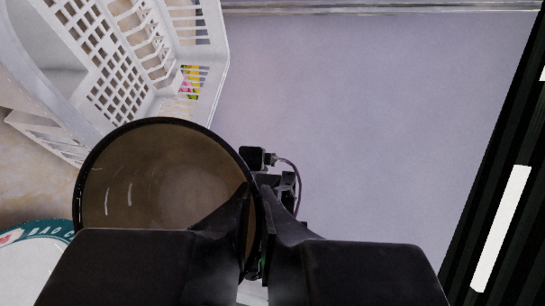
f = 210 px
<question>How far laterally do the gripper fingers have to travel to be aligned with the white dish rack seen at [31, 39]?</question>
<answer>Left 21.1 centimeters</answer>
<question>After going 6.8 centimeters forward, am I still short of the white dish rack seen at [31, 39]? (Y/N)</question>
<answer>Y</answer>
